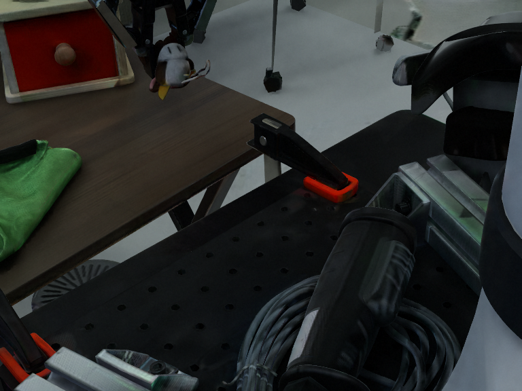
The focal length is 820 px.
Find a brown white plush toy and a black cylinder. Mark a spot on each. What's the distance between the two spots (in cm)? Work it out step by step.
Brown white plush toy: pixel (175, 60), depth ≈ 82.4 cm
Black cylinder: pixel (361, 300), depth ≈ 46.7 cm
Offset in the image plane ≈ 24.2 cm
Depth offset = 82.4 - 46.7 = 35.7 cm
Straight-line distance = √(offset in the image plane² + depth offset²) = √(24.2² + 35.7²) = 43.1 cm
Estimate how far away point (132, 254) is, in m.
1.822
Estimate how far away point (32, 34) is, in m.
0.904
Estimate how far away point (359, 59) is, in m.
2.576
